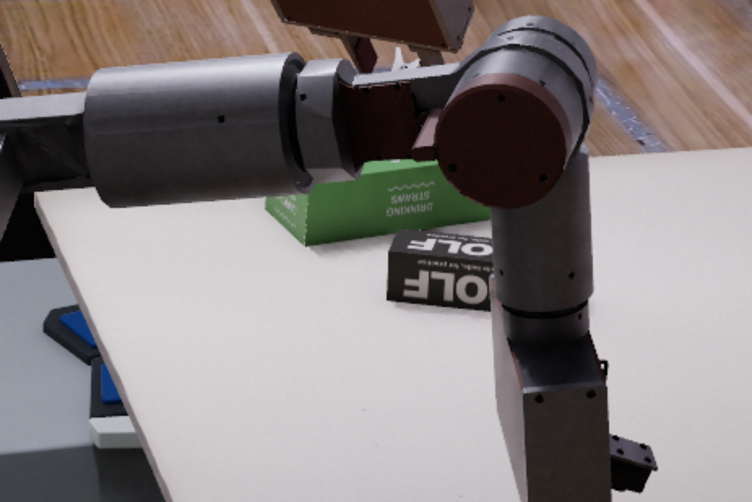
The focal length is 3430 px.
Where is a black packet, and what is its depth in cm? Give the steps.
Location: (410, 272)
Opposite edges: (436, 305), (444, 233)
Size in pixels = √((444 − 436)² + (305 − 233)²) = 72 px
Real size ≈ 5.1 cm
Distance from the camera = focal length × real size / size in pixels = 3430 × 5.1 / 72 = 243.0 cm
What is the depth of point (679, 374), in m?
2.25
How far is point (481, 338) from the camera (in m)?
2.29
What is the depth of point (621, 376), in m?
2.25
